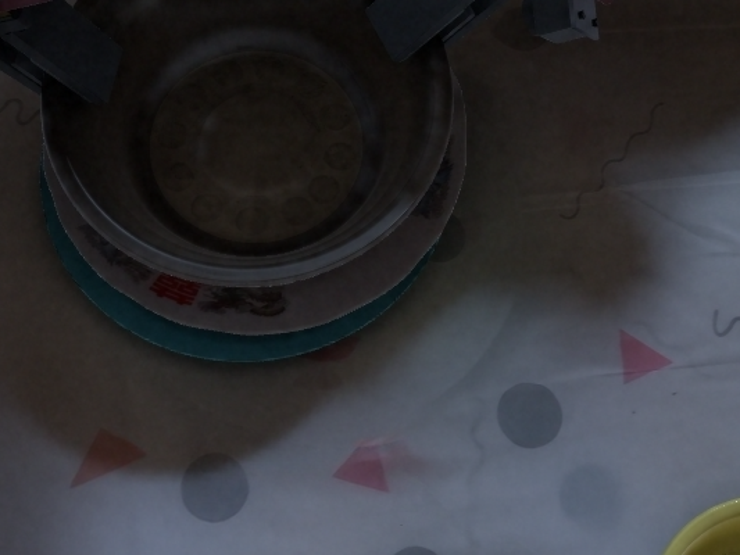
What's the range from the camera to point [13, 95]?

0.518 m

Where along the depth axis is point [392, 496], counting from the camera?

0.461 m

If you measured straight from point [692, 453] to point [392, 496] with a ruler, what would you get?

0.146 m

